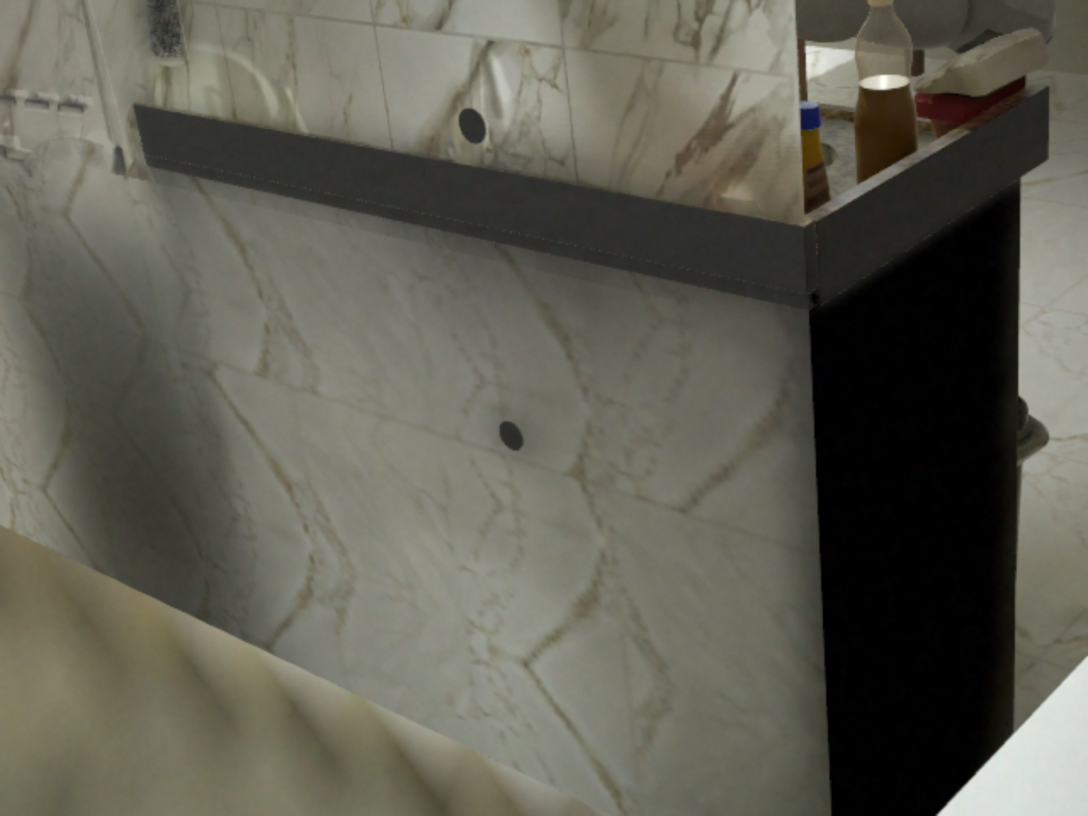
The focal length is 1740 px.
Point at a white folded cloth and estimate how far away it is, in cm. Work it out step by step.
Pixel: (998, 56)
Edge pixels: (971, 49), (992, 91)
Apparent span = √((992 - 971)² + (91 - 49)²) = 47 px
Real span ≈ 5.5 cm
Depth = focal length × real span / apparent span = 1740 × 5.5 / 47 = 203.6 cm
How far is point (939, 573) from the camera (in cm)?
221.4
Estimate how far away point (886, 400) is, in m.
2.011
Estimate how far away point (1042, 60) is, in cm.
209.0
